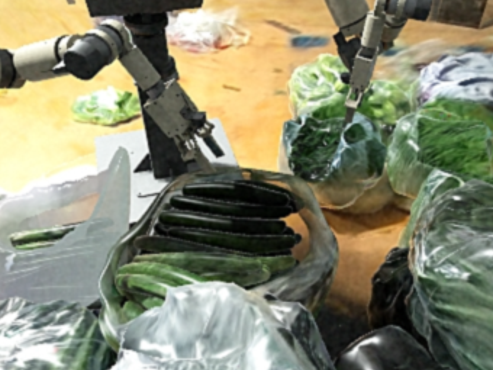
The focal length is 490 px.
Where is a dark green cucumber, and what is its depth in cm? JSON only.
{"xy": [232, 190], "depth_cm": 107.6}
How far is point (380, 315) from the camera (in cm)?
118.5
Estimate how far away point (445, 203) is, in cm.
107.2
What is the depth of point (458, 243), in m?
0.970
